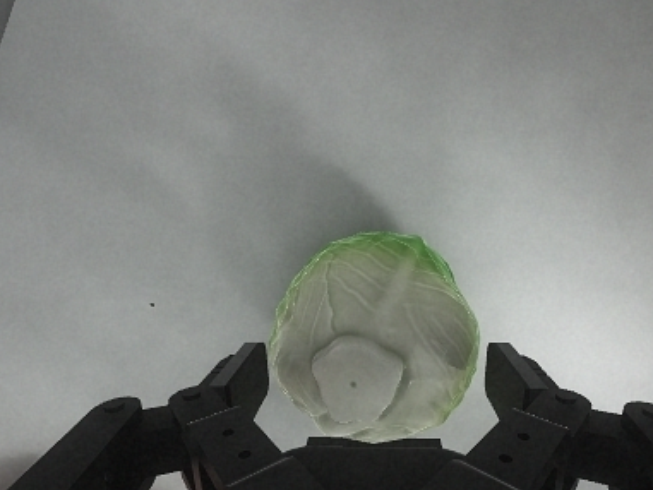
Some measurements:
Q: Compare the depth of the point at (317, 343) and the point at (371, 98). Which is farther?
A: the point at (371, 98)
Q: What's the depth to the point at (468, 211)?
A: 22.6cm
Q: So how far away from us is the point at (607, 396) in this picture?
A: 22.9cm
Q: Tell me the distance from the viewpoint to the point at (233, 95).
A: 23.6cm
